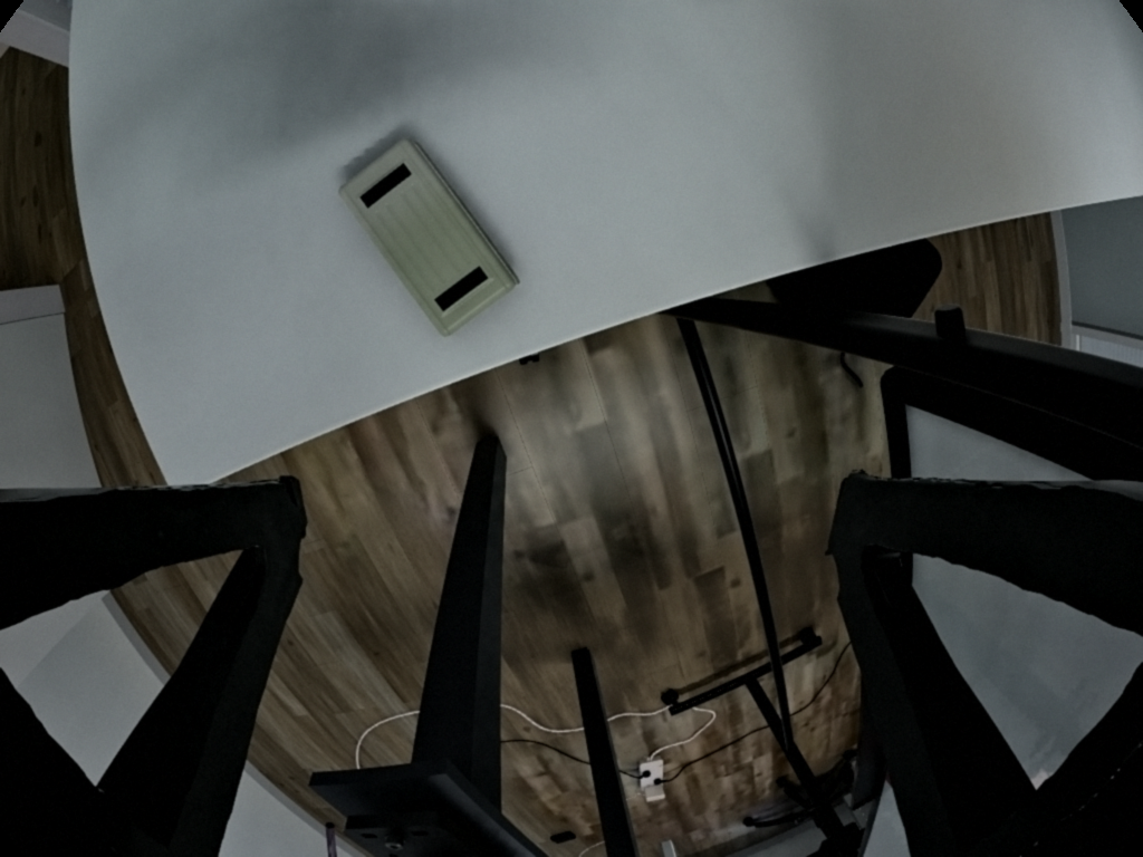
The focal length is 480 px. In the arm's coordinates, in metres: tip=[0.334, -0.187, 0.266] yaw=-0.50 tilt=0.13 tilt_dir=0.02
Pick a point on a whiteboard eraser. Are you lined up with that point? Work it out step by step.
Whiteboard eraser: pixel (416, 248)
Where the gripper would land: (527, 344)
Gap right in the image ≈ -0.060 m
Gap up in the image ≈ 0.060 m
Image right, in the arm's axes = (cos(yaw), sin(yaw)) = (cos(-0.50), sin(-0.50)) = (0.878, -0.479)
Image up, in the arm's axes = (-sin(yaw), cos(yaw)) = (0.479, 0.878)
Move = gap right × image right + gap up × image up = -0.060 × (0.878, -0.479) + 0.060 × (0.479, 0.878) = (-0.024, 0.081) m
Target = tip + move = (0.334, -0.187) + (-0.024, 0.081) = (0.310, -0.106) m
Distance to move = √((-0.024)² + 0.081²) = 0.084 m
Lined up (within 0.02 m)? 0.084 ≥ 0.02, so no
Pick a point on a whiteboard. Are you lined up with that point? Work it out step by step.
Whiteboard: pixel (1009, 383)
Where the gripper would land: (527, 344)
Gap right in the image ≈ 0.214 m
Gap up in the image ≈ 0.011 m (measured parallel to the ground, though from here the point appears below the landing spot)
Image right, in the arm's axes = (cos(yaw), sin(yaw)) = (cos(-0.50), sin(-0.50)) = (0.878, -0.479)
Image up, in the arm's axes = (-sin(yaw), cos(yaw)) = (0.479, 0.878)
Move = gap right × image right + gap up × image up = 0.214 × (0.878, -0.479) + 0.011 × (0.479, 0.878) = (0.193, -0.093) m
Target = tip + move = (0.334, -0.187) + (0.193, -0.093) = (0.527, -0.280) m
Distance to move = √(0.193² + (-0.093)²) = 0.214 m
Lined up (within 0.02 m)? 0.214 ≥ 0.02, so no
